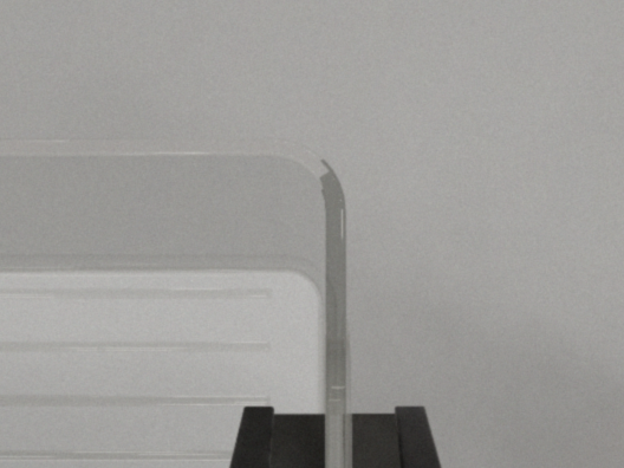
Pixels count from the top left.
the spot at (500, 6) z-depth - 278 millimetres
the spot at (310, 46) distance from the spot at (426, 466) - 150 millimetres
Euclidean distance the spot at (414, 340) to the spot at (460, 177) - 41 millimetres
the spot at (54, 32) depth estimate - 280 millimetres
